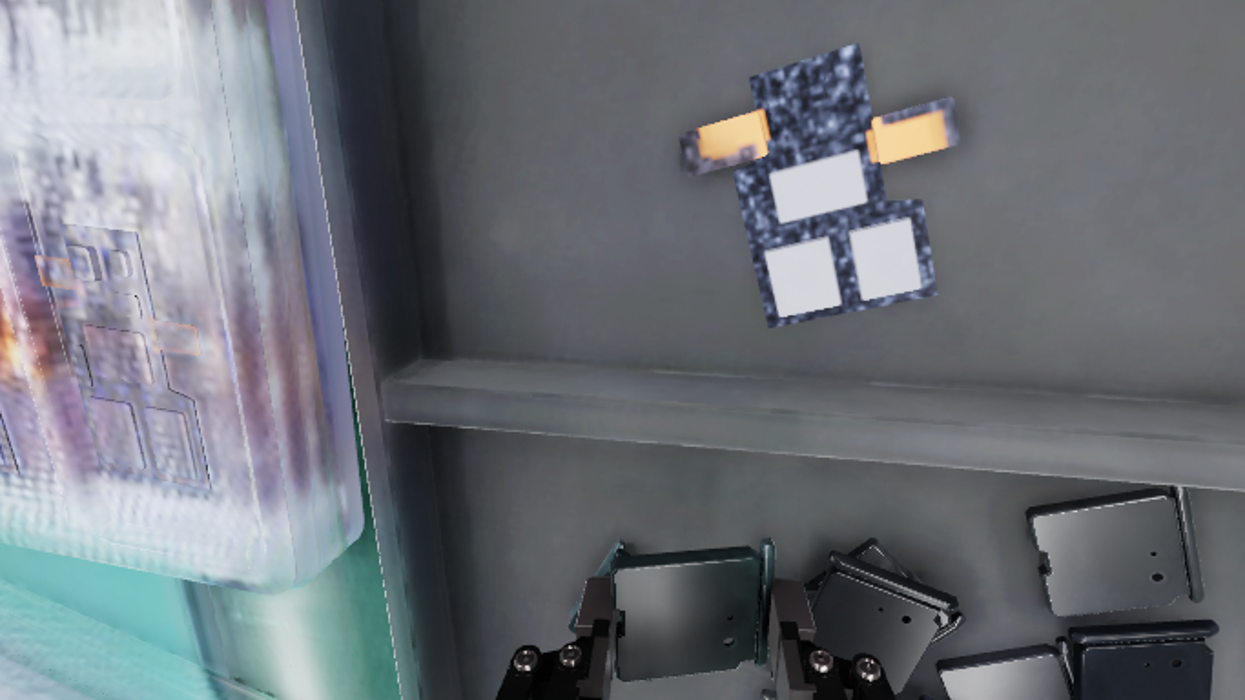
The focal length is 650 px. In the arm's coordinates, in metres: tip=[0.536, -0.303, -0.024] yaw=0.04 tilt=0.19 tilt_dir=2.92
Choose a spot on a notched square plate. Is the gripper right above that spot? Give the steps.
Notched square plate: pixel (1085, 573)
Going straight down, the gripper lands at: (719, 499)
Offset right in the picture ≈ 0.111 m
Offset up in the picture ≈ -0.007 m
Picture right, in the arm's axes = (cos(yaw), sin(yaw)) = (cos(0.04), sin(0.04)) = (0.999, 0.040)
Picture up, in the arm's axes = (-sin(yaw), cos(yaw)) = (-0.040, 0.999)
Move = offset right × picture right + offset up × picture up = 0.111 × (0.999, 0.040) + (-0.007) × (-0.040, 0.999) = (0.111, -0.003) m
Target = tip + move = (0.536, -0.303) + (0.111, -0.003) = (0.647, -0.306) m
Length of the move = √(0.111² + (-0.003)²) = 0.111 m
Lined up (within 0.02 m)? 0.111 ≥ 0.02, so no
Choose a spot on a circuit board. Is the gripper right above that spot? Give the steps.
Circuit board: pixel (841, 247)
Going straight down, the gripper lands at: (719, 499)
Offset right in the picture ≈ 0.032 m
Offset up in the picture ≈ 0.087 m
Picture right, in the arm's axes = (cos(yaw), sin(yaw)) = (cos(0.04), sin(0.04)) = (0.999, 0.040)
Picture up, in the arm's axes = (-sin(yaw), cos(yaw)) = (-0.040, 0.999)
Move = offset right × picture right + offset up × picture up = 0.032 × (0.999, 0.040) + 0.087 × (-0.040, 0.999) = (0.028, 0.088) m
Target = tip + move = (0.536, -0.303) + (0.028, 0.088) = (0.564, -0.215) m
Length of the move = √(0.028² + 0.088²) = 0.092 m
Lined up (within 0.02 m)? 0.092 ≥ 0.02, so no
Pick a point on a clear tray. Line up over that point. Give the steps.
Clear tray: pixel (17, 689)
Going straight down, the gripper lands at: (719, 499)
Offset right in the picture ≈ -0.320 m
Offset up in the picture ≈ -0.126 m
Picture right, in the arm's axes = (cos(yaw), sin(yaw)) = (cos(0.04), sin(0.04)) = (0.999, 0.040)
Picture up, in the arm's axes = (-sin(yaw), cos(yaw)) = (-0.040, 0.999)
Move = offset right × picture right + offset up × picture up = -0.320 × (0.999, 0.040) + (-0.126) × (-0.040, 0.999) = (-0.315, -0.139) m
Target = tip + move = (0.536, -0.303) + (-0.315, -0.139) = (0.221, -0.442) m
Length of the move = √((-0.315)² + (-0.139)²) = 0.344 m
Lined up to begin with (within 0.02 m)? 0.344 ≥ 0.02, so no
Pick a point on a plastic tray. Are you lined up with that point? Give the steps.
Plastic tray: pixel (102, 137)
Going straight down, the gripper lands at: (719, 499)
Offset right in the picture ≈ -0.191 m
Offset up in the picture ≈ 0.117 m
Picture right, in the arm's axes = (cos(yaw), sin(yaw)) = (cos(0.04), sin(0.04)) = (0.999, 0.040)
Picture up, in the arm's axes = (-sin(yaw), cos(yaw)) = (-0.040, 0.999)
Move = offset right × picture right + offset up × picture up = -0.191 × (0.999, 0.040) + 0.117 × (-0.040, 0.999) = (-0.195, 0.109) m
Target = tip + move = (0.536, -0.303) + (-0.195, 0.109) = (0.341, -0.194) m
Length of the move = √((-0.195)² + 0.109²) = 0.223 m
Lined up (within 0.02 m)? 0.223 ≥ 0.02, so no
